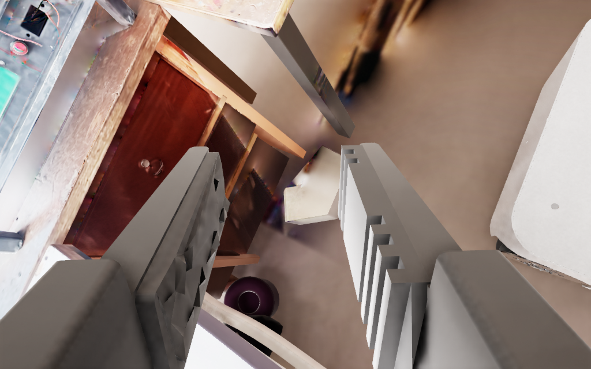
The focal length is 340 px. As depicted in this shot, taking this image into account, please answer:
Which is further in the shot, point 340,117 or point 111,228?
point 340,117

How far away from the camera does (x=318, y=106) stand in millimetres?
951

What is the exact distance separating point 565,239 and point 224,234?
2.682 ft

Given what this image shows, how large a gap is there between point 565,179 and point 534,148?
85mm

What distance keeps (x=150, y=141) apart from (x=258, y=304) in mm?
690

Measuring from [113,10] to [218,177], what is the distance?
555mm

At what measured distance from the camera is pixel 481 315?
25mm

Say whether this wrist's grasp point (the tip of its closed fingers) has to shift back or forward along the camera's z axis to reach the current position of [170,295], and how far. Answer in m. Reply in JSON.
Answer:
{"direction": "back", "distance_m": 0.032}

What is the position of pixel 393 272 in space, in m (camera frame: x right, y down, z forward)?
(0.010, 0.009, 0.035)

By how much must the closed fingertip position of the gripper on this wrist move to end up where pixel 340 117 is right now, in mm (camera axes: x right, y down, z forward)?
(138, -199, 950)

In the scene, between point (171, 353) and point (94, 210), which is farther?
point (94, 210)

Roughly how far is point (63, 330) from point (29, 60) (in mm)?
550

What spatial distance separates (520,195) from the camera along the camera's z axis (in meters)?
0.680

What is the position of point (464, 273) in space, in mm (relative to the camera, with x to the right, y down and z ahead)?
(14, 8, 29)

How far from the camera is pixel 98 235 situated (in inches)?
23.92

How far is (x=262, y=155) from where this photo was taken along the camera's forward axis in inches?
41.01

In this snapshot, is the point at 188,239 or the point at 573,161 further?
the point at 573,161

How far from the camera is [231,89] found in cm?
122.1

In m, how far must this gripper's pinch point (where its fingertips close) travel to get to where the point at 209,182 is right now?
0.018

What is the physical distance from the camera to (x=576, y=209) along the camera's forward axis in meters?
0.643

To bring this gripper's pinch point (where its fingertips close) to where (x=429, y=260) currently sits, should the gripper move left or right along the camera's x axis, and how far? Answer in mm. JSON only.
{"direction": "right", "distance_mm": 17}

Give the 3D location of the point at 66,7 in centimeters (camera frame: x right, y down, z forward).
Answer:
(-29.7, -23.0, 44.2)

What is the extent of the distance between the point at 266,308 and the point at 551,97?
92.6 centimetres

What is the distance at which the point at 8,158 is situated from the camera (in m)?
0.444

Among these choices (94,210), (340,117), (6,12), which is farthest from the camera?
(340,117)

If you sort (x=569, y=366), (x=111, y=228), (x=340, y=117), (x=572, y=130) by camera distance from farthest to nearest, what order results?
(x=340, y=117) > (x=572, y=130) > (x=111, y=228) > (x=569, y=366)

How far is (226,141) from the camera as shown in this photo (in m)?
0.816
